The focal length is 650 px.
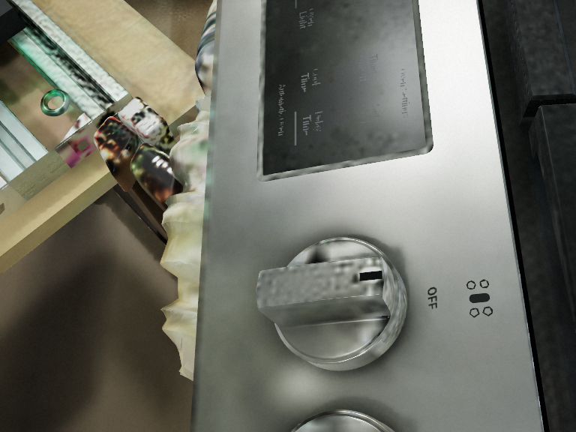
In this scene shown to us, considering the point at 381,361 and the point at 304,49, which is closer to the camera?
the point at 381,361

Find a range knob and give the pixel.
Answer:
(361, 300)

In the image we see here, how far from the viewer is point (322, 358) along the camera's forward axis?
0.24 metres

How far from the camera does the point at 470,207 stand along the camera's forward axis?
0.26 metres

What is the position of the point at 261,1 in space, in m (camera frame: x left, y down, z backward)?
(0.014, -0.114, -0.346)

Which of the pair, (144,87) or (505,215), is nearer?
(505,215)

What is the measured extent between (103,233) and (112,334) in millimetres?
210

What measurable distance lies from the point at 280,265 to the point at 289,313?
0.05 metres

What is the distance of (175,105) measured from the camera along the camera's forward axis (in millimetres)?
542

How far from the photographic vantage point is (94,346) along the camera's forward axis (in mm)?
1207

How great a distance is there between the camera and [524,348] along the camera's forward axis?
0.762ft

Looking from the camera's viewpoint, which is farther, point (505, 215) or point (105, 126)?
point (105, 126)

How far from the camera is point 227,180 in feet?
1.01

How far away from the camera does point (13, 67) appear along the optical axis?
57.6cm

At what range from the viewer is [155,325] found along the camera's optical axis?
3.981 ft

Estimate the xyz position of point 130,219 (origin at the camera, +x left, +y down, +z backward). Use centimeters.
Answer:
(31.5, 0.7, -131.0)

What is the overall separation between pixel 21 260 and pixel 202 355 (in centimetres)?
113.0

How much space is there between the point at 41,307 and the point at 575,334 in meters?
1.17
